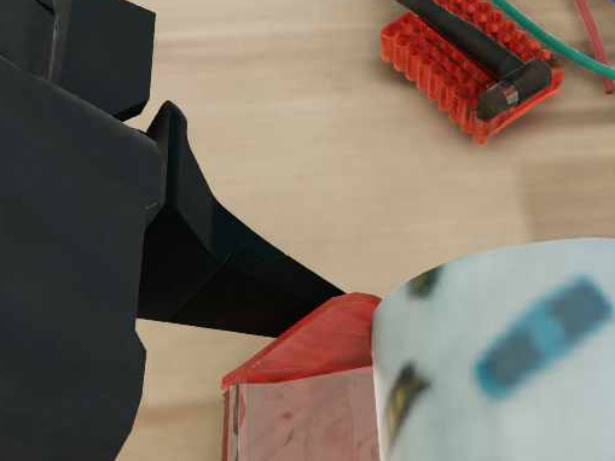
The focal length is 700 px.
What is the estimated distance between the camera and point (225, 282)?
0.171 m

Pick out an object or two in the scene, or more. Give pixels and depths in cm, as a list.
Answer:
- tape roll (512, 436): 12.2 cm

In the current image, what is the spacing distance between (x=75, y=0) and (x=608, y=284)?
12.5cm

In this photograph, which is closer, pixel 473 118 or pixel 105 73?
pixel 105 73

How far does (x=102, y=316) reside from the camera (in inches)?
3.13

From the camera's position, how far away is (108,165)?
0.088m

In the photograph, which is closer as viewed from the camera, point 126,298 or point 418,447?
point 126,298

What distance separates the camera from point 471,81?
0.922ft

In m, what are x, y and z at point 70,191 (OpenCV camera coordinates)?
(-0.026, -0.004, 0.082)

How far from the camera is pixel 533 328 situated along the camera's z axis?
0.130m

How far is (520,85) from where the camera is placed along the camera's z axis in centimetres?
26.5

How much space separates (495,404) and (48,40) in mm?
93

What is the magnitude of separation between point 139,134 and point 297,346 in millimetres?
103

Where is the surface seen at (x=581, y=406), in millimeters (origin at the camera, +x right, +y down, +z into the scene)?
(50, 32, 121)

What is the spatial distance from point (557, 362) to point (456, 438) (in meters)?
0.024

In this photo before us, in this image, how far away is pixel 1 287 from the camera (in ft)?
0.237

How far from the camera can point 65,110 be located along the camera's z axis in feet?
0.284

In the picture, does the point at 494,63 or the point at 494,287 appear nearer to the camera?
the point at 494,287
